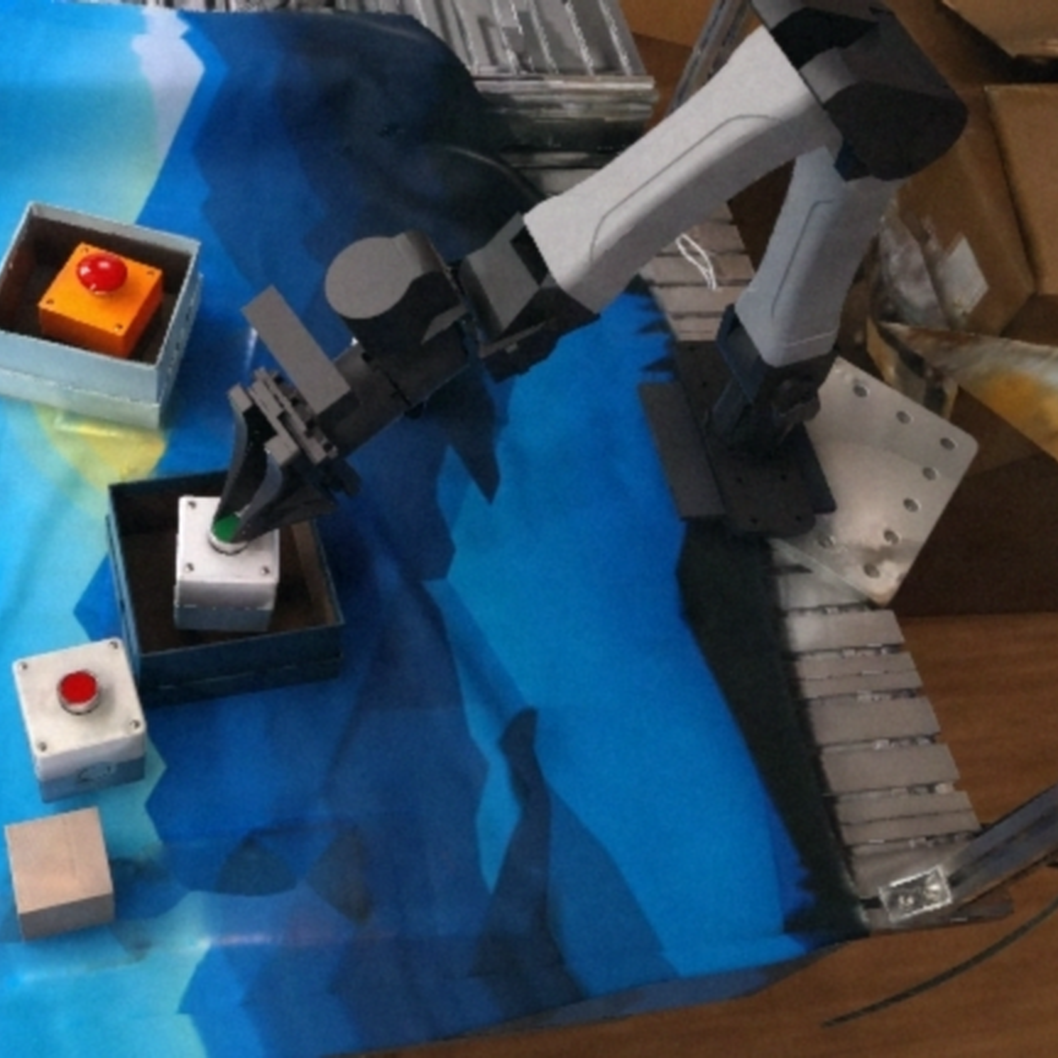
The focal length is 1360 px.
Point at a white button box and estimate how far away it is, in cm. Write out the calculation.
Position in the image: (224, 591)
Edge pixels: (176, 562), (278, 566)
Apparent span = sqrt((278 - 176)^2 + (566 - 562)^2) = 102 px
Actual span ≈ 7.1 cm
Distance from the camera = focal length * actual span / apparent span = 1360 * 7.1 / 102 = 94.7 cm
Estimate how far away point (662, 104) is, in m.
2.61
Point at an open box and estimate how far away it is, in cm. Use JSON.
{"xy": [42, 260], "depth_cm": 118.3}
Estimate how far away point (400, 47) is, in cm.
129.0
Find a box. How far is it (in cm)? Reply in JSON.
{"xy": [153, 415], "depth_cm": 109.7}
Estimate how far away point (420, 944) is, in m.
0.92
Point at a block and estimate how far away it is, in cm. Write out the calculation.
Position in the image: (47, 900)
Edge pixels: (12, 883), (107, 864)
Apparent span = sqrt((107 - 12)^2 + (883 - 864)^2) = 97 px
Actual span ≈ 5.8 cm
Distance from the camera = focal length * actual span / apparent span = 1360 * 5.8 / 97 = 81.3 cm
